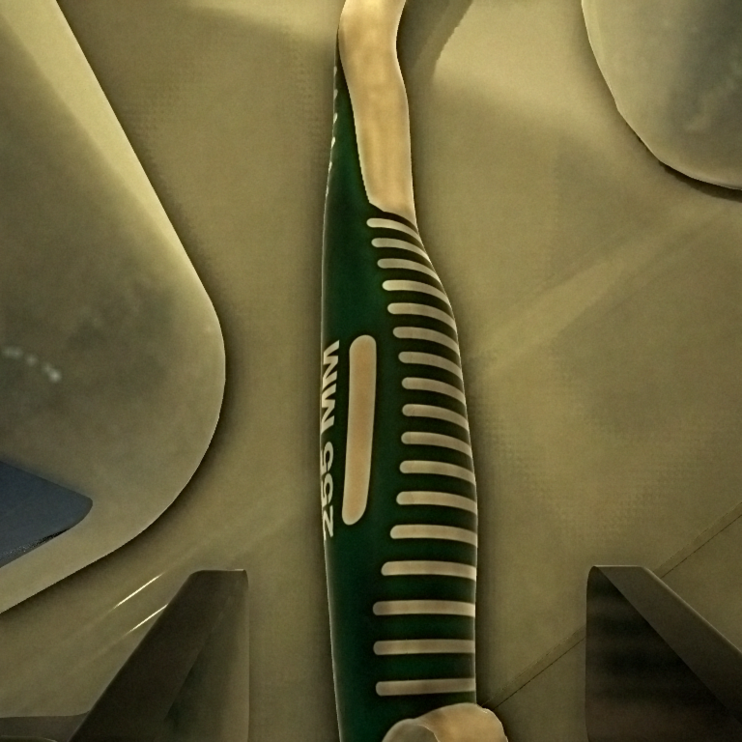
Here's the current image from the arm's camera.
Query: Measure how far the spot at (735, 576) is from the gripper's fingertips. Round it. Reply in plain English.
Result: 0.06 meters from the fingertips.
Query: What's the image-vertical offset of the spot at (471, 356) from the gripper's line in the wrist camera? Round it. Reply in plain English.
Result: Move 0.03 meters up.
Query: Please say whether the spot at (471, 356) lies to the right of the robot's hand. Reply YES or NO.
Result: YES
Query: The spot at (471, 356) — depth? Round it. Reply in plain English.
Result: 0.14 meters or so.
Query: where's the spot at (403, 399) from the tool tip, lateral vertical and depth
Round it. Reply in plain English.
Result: 0.00 meters left, 0.03 meters up and 0.03 meters forward from the fingertips.
